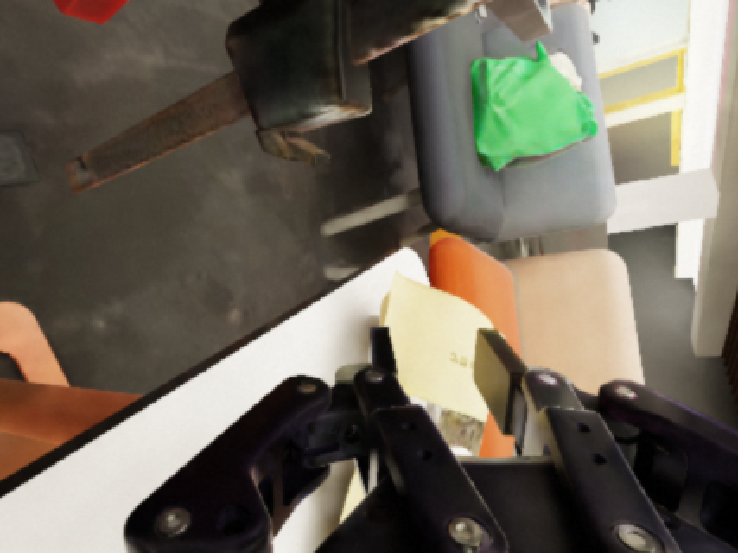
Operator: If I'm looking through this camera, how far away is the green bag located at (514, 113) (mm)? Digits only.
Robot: 1292
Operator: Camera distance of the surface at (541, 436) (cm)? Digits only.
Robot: 10.1
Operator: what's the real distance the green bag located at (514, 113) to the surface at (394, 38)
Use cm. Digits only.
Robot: 130.7
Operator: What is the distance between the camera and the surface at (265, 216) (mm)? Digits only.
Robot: 1130
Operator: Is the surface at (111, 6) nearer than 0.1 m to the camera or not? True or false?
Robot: False.
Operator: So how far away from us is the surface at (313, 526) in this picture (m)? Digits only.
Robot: 0.186
